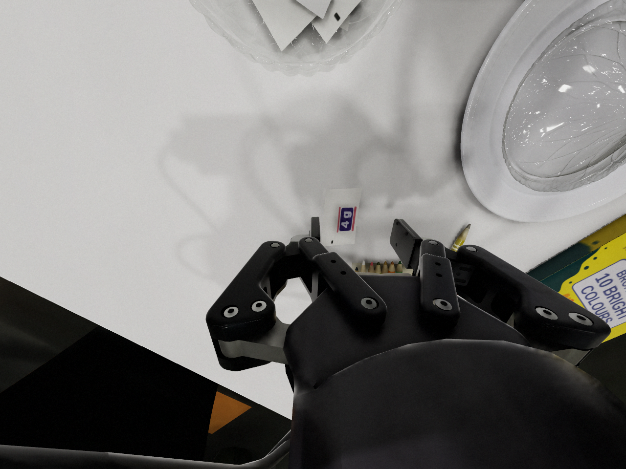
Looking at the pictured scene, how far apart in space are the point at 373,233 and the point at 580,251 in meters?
0.211

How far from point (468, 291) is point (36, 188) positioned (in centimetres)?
35.9

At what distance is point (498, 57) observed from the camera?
0.145m

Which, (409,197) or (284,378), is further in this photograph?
(284,378)

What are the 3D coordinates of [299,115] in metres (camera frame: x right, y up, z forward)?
(-0.011, 0.096, 0.170)

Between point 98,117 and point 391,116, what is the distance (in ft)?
0.773

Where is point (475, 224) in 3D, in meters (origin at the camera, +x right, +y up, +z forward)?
(0.164, 0.010, 0.213)

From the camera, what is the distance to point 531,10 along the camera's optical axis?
13.5 cm

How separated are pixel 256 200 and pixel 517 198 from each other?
0.788 feet

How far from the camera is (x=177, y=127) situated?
173 millimetres

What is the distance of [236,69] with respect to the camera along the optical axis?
0.514 feet

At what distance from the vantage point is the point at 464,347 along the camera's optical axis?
3.8 centimetres

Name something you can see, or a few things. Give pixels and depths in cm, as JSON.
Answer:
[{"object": "small packet", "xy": [335, 230], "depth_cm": 21.2}]

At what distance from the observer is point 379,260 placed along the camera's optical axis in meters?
0.231

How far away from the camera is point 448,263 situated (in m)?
0.096

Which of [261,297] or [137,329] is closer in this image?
[261,297]

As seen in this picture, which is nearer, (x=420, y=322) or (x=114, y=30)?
(x=420, y=322)

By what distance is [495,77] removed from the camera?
0.151 meters
